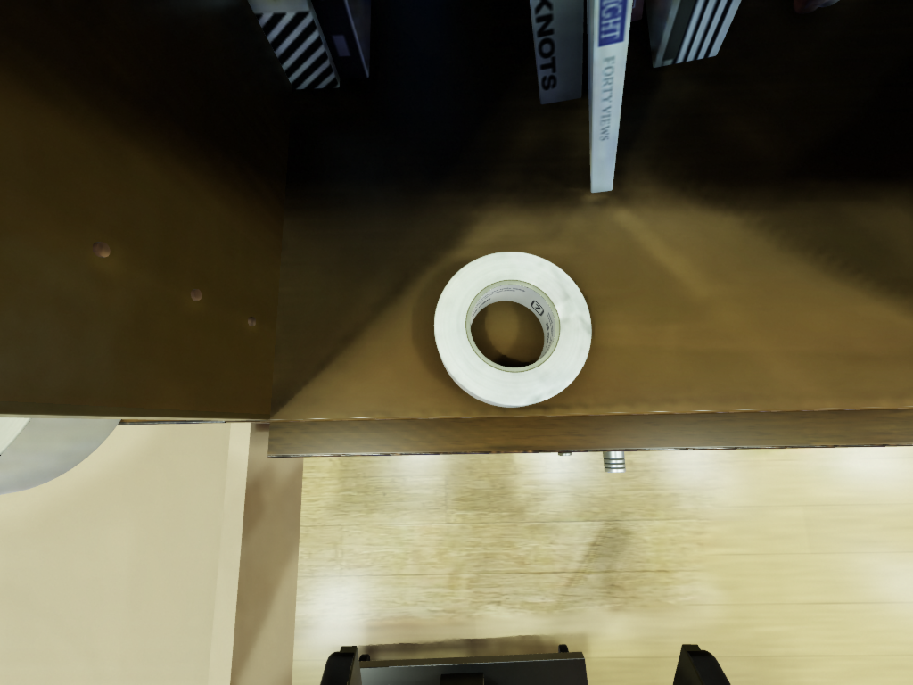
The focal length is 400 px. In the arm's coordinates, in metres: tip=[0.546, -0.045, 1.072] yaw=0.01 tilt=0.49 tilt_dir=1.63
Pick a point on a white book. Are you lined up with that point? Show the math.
White book: pixel (611, 37)
Spot straight below the gripper: (472, 443)
Offset right in the picture ~ 0.029 m
Offset up in the picture ~ 0.161 m
Picture right, in the arm's axes = (cos(yaw), sin(yaw)) = (cos(0.01), sin(0.01)) = (1.000, 0.010)
Picture up, in the arm's axes = (-sin(yaw), cos(yaw)) = (-0.010, 1.000)
Move = offset right * picture right + offset up * picture up = 0.029 * (1.000, 0.010) + 0.161 * (-0.010, 1.000) = (0.027, 0.161) m
Goal = tip + move = (0.546, -0.045) + (0.027, 0.161) = (0.573, 0.116) m
Distance to move = sqrt(0.027**2 + 0.161**2) = 0.163 m
Lined up (within 0.02 m)? 0.163 >= 0.02, so no
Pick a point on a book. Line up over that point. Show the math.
Book: pixel (560, 44)
Spot straight below the gripper: (472, 443)
Offset right in the picture ~ 0.027 m
Offset up in the picture ~ 0.207 m
Picture right, in the arm's axes = (cos(yaw), sin(yaw)) = (cos(0.01), sin(0.01)) = (1.000, 0.010)
Picture up, in the arm's axes = (-sin(yaw), cos(yaw)) = (-0.010, 1.000)
Move = offset right * picture right + offset up * picture up = 0.027 * (1.000, 0.010) + 0.207 * (-0.010, 1.000) = (0.025, 0.207) m
Goal = tip + move = (0.546, -0.045) + (0.025, 0.207) = (0.571, 0.162) m
Distance to move = sqrt(0.025**2 + 0.207**2) = 0.209 m
Lined up already (within 0.02 m)? 0.209 >= 0.02, so no
